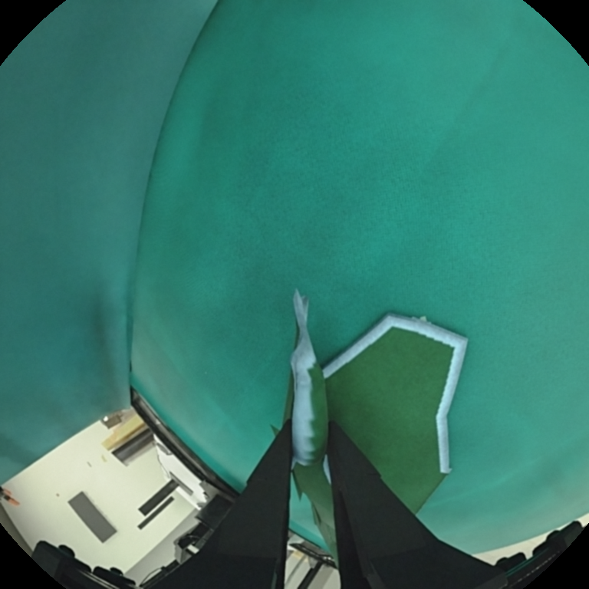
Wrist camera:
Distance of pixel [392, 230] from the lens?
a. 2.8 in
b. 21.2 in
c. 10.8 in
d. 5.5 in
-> d. 5.5 in
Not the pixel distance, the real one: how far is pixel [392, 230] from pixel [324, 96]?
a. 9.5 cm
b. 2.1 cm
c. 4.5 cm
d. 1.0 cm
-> a. 9.5 cm
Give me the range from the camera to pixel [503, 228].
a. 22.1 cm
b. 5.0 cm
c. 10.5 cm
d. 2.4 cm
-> c. 10.5 cm
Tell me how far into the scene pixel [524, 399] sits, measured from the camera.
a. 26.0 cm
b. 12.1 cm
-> b. 12.1 cm
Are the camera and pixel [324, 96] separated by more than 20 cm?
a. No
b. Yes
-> a. No
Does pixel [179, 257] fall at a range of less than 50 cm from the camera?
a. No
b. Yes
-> b. Yes
